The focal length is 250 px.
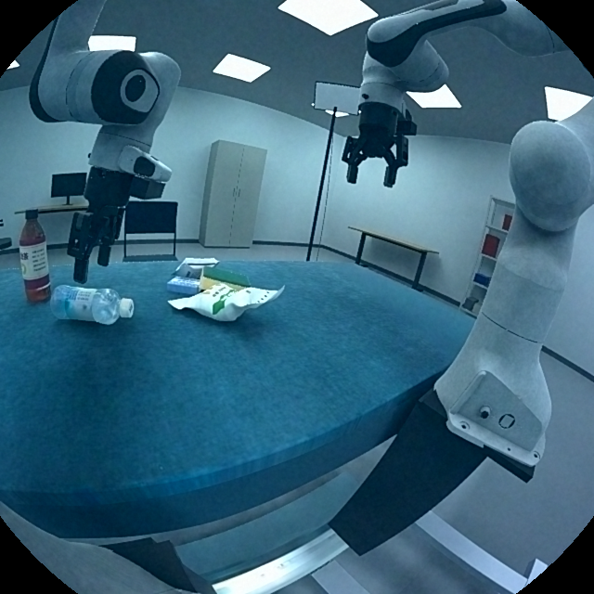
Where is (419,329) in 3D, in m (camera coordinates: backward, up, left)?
(-0.567, -0.078, -0.300)

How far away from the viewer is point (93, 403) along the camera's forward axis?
201mm

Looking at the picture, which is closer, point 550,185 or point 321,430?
point 550,185

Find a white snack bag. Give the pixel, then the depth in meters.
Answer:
(222, 296), 0.437 meters

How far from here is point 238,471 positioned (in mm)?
200

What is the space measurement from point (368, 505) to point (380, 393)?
0.31m

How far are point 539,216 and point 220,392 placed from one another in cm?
42.3

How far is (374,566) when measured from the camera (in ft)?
1.55

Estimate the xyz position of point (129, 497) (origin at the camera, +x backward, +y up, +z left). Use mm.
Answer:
(-141, -178, 149)

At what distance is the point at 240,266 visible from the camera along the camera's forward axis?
782mm

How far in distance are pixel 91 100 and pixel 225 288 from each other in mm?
377

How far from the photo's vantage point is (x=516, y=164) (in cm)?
16.1

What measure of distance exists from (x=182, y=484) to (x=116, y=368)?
0.592ft

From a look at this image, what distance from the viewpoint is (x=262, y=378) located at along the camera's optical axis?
321 millimetres

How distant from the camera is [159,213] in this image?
1.58m

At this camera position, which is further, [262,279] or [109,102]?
[262,279]

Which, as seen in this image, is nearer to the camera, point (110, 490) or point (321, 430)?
point (110, 490)

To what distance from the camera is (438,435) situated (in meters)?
0.29

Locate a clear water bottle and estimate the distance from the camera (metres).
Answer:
(109, 301), 0.325 metres
